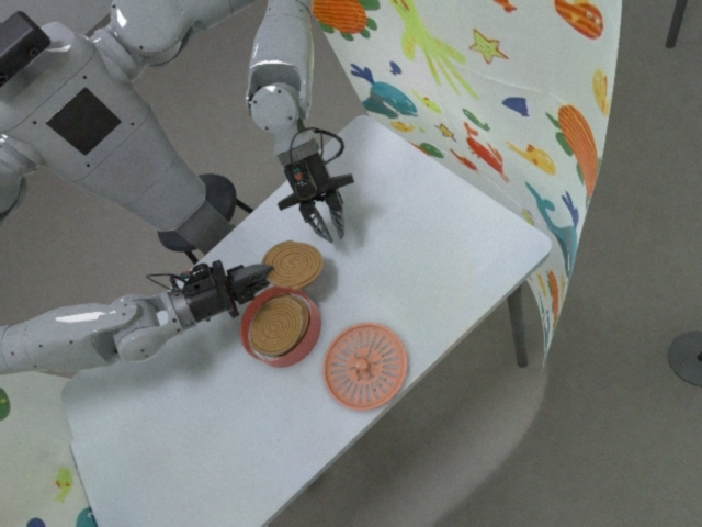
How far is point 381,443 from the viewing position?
60.52 inches

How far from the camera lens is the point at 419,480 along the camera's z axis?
144.9 cm

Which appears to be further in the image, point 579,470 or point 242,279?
point 579,470

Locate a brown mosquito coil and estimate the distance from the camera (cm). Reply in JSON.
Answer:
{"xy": [291, 255], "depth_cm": 93.1}

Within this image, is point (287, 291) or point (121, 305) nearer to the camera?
point (121, 305)

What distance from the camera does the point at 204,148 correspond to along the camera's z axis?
2530 mm

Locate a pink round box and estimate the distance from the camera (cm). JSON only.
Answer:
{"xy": [307, 344], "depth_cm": 91.1}

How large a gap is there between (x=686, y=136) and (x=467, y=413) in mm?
1222

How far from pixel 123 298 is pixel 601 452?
1283 mm

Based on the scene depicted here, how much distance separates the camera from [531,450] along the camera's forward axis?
54.58 inches

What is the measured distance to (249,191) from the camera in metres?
2.268

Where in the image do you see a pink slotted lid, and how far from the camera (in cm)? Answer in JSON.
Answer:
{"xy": [364, 371], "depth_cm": 87.4}

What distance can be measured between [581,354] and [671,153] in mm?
797

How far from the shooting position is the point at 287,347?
0.909m

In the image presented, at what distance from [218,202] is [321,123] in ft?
2.917

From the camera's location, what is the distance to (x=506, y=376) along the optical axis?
4.933ft

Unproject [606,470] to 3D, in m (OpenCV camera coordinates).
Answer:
(0.694, 0.563, 1.305)

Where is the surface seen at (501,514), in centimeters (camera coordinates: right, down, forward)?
(42.1, 70.0, 133.9)

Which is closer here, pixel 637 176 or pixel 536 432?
pixel 536 432

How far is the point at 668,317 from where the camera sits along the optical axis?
4.678 feet
